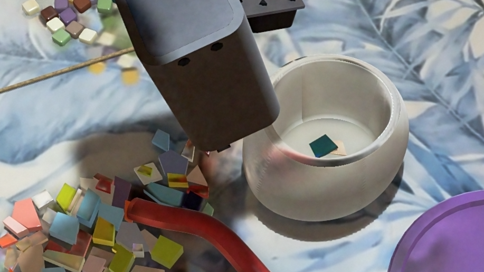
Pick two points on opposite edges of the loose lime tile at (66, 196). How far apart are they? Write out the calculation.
Physical span ≈ 1.6 cm
Edges: (61, 207), (72, 187)
Apparent span = sqrt((72 - 61)^2 + (207 - 187)^2) = 23 px
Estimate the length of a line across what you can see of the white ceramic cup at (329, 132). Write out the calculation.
Physical span ≈ 11.4 cm
Edges: (292, 219), (361, 60)
Apparent span = sqrt((361 - 292)^2 + (219 - 60)^2) = 173 px
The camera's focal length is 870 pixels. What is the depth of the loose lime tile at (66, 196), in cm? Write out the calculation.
Depth = focal length * physical span / apparent span = 870 * 1.6 / 23 = 60.5 cm
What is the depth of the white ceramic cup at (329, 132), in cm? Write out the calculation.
Depth = focal length * physical span / apparent span = 870 * 11.4 / 173 = 57.3 cm
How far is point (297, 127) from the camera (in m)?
0.622
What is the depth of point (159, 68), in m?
0.346
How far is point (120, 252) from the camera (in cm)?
57.6
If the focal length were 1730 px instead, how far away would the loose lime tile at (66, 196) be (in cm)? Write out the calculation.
Depth = focal length * physical span / apparent span = 1730 * 1.6 / 23 = 120.3 cm
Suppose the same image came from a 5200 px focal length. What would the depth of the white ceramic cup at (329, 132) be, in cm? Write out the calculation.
Depth = focal length * physical span / apparent span = 5200 * 11.4 / 173 = 342.7 cm
